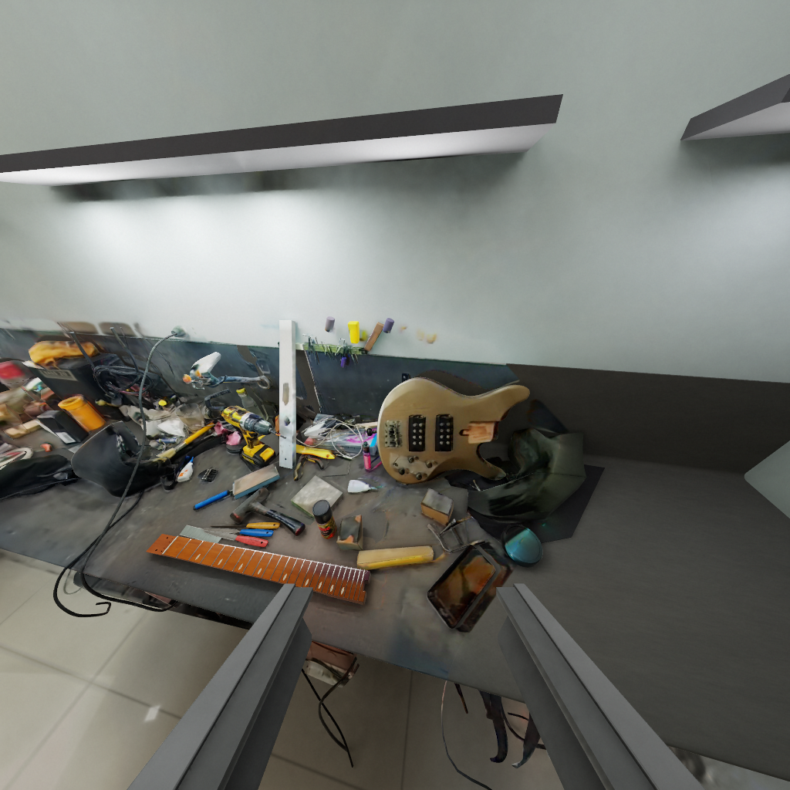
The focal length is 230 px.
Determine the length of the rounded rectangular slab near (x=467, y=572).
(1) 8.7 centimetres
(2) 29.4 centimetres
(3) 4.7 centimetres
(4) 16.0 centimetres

(4) 16.0 centimetres

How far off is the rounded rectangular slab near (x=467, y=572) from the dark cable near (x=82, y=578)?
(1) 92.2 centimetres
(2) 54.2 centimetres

(1) 92.2 centimetres

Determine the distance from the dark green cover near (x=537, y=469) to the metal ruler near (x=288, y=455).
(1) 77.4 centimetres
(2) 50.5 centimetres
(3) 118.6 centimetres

(1) 77.4 centimetres

